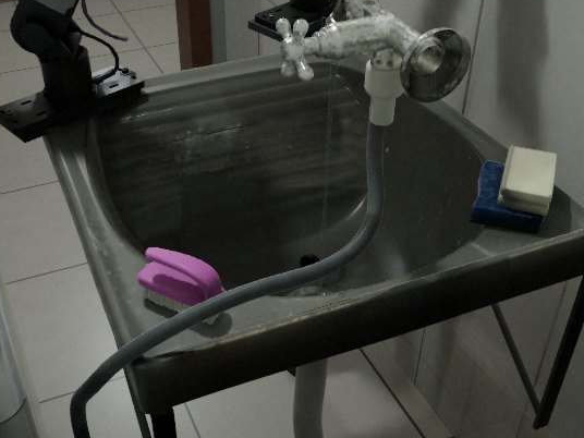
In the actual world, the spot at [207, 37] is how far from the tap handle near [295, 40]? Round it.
Around 187 centimeters

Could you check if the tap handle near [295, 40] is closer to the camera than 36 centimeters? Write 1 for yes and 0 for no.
0

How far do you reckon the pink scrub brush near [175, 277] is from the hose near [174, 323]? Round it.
Around 9 centimeters

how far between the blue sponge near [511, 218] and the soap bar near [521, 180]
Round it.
Around 4 centimeters

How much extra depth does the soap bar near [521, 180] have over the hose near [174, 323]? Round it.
Around 19 centimeters

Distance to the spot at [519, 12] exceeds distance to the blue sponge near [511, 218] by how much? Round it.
Around 35 centimeters

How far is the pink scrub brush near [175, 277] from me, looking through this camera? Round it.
Around 68 centimeters

